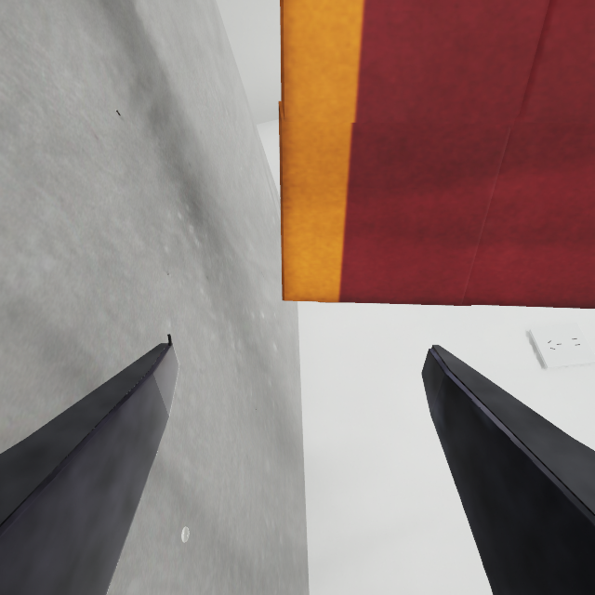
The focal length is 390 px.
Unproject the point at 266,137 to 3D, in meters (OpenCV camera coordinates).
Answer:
(-0.113, -0.584, 1.427)

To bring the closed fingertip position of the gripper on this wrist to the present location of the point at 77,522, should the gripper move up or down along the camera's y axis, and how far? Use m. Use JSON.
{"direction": "down", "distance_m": 0.023}

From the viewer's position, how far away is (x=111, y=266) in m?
0.247

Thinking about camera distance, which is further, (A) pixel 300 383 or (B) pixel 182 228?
(A) pixel 300 383

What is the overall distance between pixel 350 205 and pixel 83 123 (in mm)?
195

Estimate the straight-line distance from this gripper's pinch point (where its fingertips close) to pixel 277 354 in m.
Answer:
0.551

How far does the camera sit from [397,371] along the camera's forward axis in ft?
2.584

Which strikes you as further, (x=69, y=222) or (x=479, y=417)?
(x=69, y=222)

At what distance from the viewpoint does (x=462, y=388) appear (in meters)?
0.082

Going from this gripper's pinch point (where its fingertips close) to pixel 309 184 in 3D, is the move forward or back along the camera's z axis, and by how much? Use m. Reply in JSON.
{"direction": "forward", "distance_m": 0.037}

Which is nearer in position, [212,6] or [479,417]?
[479,417]

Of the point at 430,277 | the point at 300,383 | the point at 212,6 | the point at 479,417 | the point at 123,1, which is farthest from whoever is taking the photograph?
the point at 300,383

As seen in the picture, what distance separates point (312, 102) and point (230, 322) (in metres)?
0.343

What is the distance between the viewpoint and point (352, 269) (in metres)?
0.158

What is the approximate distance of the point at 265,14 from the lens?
1.216 m

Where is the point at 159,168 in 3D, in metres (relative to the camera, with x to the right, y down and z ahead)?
(-0.118, -0.110, 0.335)

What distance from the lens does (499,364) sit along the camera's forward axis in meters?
0.749

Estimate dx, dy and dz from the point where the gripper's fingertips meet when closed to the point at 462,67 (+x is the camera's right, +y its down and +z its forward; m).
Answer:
(0.050, -0.084, 0.017)

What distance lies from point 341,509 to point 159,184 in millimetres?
596

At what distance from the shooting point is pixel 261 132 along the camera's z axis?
1454mm

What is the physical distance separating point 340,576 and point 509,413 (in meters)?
0.679

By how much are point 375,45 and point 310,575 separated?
720 mm

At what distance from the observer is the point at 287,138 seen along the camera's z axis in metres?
0.133

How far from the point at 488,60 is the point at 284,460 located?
0.565 m

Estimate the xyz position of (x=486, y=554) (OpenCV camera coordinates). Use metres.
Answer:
(0.037, 0.050, 0.077)

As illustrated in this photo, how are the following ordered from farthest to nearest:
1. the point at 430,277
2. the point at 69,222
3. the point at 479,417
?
the point at 69,222 → the point at 430,277 → the point at 479,417

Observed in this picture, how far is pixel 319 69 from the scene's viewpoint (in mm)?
122
